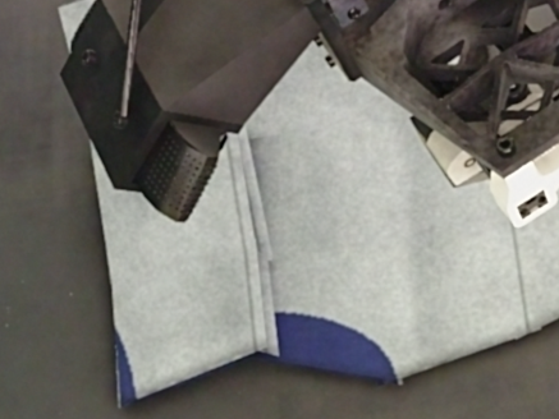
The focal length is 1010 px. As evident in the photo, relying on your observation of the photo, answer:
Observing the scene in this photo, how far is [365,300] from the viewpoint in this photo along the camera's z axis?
532 millimetres

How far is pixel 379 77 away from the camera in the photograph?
1.057 feet

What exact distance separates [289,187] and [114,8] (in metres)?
0.246

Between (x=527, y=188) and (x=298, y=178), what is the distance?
0.245 metres

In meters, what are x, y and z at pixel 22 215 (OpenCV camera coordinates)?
(-0.151, 0.003, 0.590)

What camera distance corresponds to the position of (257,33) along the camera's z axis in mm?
301

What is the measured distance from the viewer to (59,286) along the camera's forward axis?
1.879 feet

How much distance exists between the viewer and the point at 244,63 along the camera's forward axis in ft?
0.983

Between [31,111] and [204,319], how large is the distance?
0.177m

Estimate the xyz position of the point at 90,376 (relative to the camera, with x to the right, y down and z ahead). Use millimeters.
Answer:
(-104, 92, 555)

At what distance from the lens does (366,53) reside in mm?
323

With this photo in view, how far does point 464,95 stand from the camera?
1.028ft

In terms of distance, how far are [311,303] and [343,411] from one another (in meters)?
0.058

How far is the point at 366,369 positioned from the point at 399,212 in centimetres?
8.4

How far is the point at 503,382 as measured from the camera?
513 millimetres

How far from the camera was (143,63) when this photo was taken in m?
0.301

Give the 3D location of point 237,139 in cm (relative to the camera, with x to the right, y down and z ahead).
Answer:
(-2.3, -3.8, 54.5)
